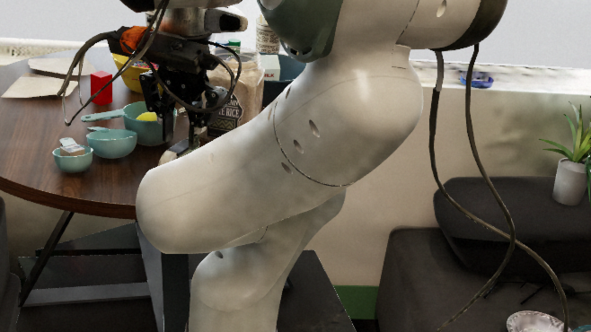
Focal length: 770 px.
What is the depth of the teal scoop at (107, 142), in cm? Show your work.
Real size ≈ 7.5 cm
Endpoints: (88, 141), (135, 145)
Size in pixels = √((135 − 88)² + (145 − 141)²) = 47 px
Depth = focal length × real size ÷ size in pixels = 770 × 7.5 ÷ 47 = 122.9 cm
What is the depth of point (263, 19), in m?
2.221
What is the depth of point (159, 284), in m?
1.678
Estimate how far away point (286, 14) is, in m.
0.581
